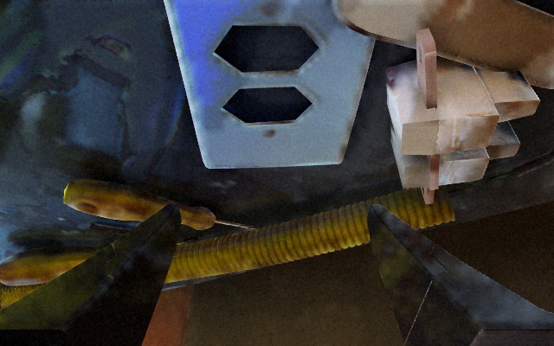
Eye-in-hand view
Prompt: What's the distance from my viewpoint to the yellow screwdriver at column 99, row 194, in cm? Answer in JSON.
Response: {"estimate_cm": 19.9}

Prompt: how far past the point at column 272, row 20 is the point at column 254, row 138, depth-wise
(Unit: cm) Answer in JSON.
Response: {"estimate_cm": 4.7}

Prompt: Given the point at column 61, row 160 and the electrical socket at column 434, row 144, return the one farther from the camera. Answer in JSON.
Response: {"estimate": "point at column 61, row 160"}

